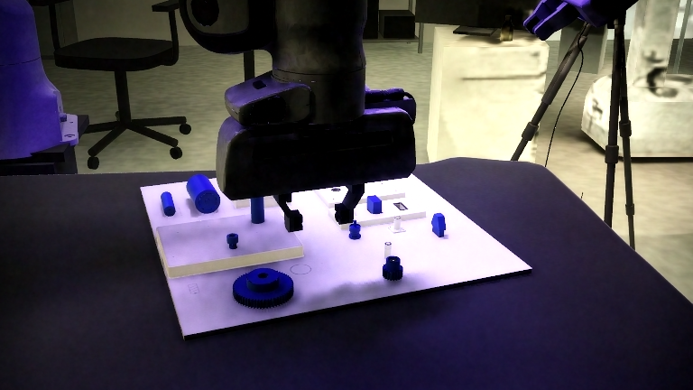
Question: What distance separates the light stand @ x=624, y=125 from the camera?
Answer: 1.943m

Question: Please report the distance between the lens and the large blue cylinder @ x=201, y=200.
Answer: 0.893m

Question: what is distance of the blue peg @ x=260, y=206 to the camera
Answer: 0.838m

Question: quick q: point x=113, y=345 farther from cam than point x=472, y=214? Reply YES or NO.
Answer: NO

